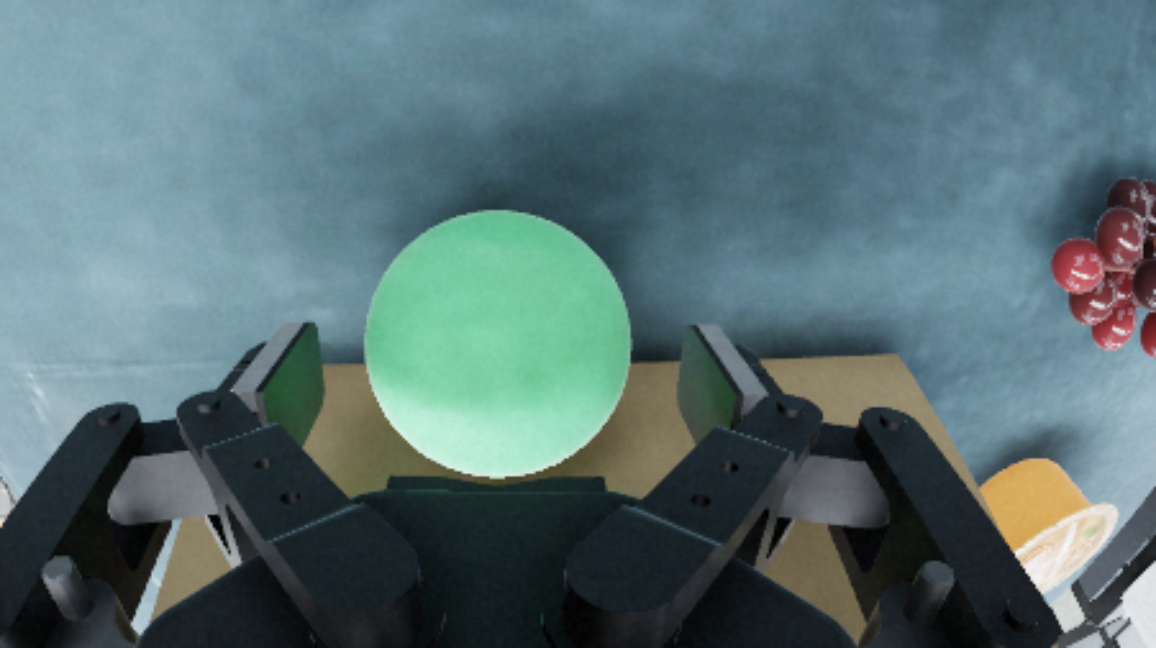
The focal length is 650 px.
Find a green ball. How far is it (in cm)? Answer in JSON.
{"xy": [490, 311], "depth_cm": 12.4}
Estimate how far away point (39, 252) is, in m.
0.17
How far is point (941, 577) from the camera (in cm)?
6.5
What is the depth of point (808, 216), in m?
0.17
